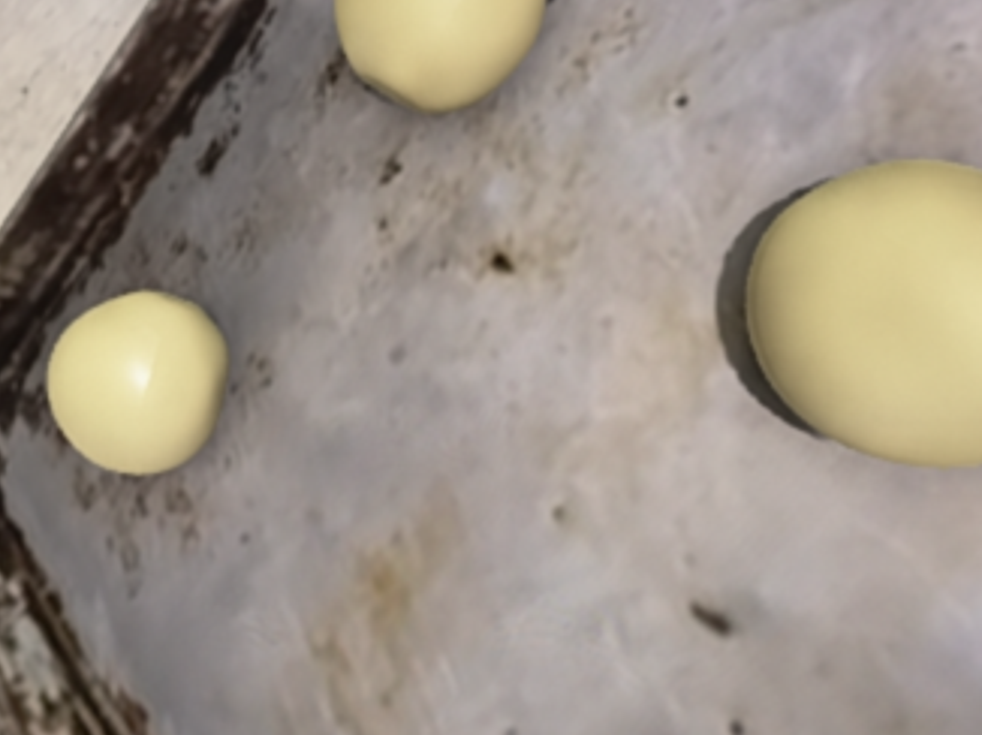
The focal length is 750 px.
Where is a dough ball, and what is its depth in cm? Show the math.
Position in the image: (938, 314)
Edge pixels: (939, 160), (939, 466)
Size in the image = 466 − 160 = 306 px
True size ≈ 5.6 cm
Depth = focal length × true size ÷ size in the image = 750 × 5.6 ÷ 306 = 13.7 cm
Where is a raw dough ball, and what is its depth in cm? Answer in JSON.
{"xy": [432, 13], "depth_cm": 19.1}
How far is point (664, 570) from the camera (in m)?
0.172
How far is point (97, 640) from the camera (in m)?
0.255
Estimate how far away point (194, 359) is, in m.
0.226
